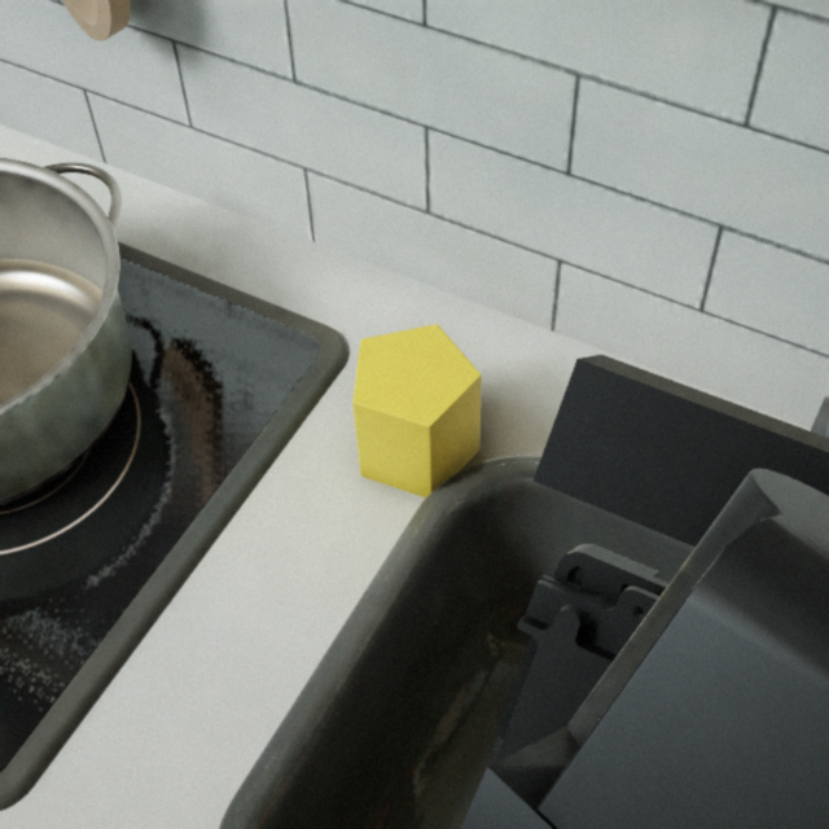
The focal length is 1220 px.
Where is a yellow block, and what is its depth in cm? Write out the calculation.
Location: (430, 421)
Opposite edges: (414, 494), (418, 327)
Size in pixels = √((418 - 414)² + (494 - 327)²) = 167 px
Real size ≈ 5.3 cm
Depth = focal length × real size / size in pixels = 1220 × 5.3 / 167 = 38.7 cm
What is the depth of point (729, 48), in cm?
31.3
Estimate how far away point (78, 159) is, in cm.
49.4
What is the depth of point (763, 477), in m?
0.17
